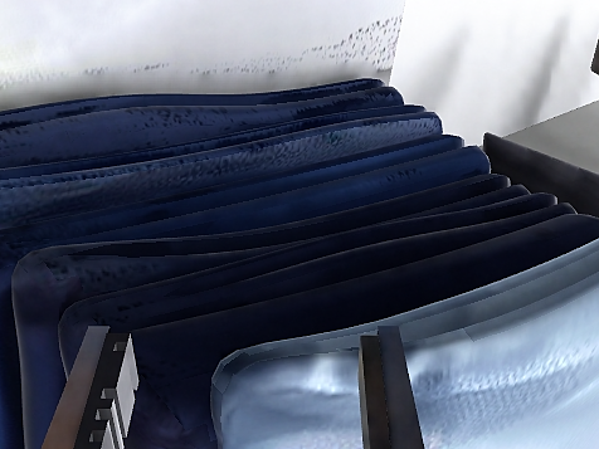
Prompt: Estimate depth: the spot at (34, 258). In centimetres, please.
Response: Around 22.6 centimetres

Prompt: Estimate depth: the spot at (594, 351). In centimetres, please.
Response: Around 23.5 centimetres

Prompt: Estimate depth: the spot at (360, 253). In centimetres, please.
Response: Around 26.2 centimetres

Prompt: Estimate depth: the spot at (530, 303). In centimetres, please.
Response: Around 22.4 centimetres

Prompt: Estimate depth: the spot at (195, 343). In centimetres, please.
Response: Around 20.8 centimetres

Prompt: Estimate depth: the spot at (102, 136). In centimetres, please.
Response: Around 28.4 centimetres

